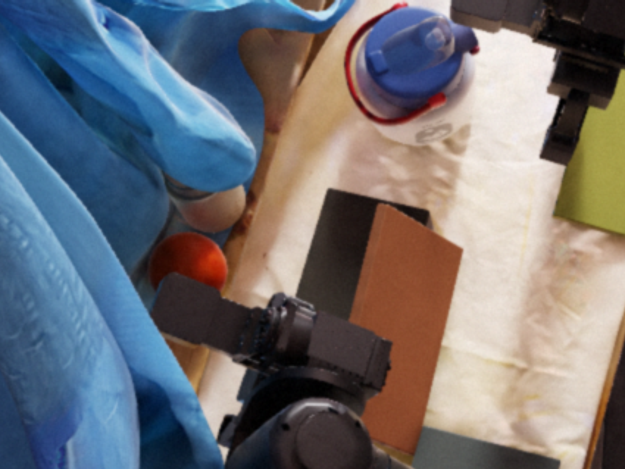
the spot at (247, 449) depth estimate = 1.21 meters
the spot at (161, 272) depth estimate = 1.52 meters
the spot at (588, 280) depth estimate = 1.59 meters
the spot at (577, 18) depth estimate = 1.35 meters
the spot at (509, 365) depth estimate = 1.58 meters
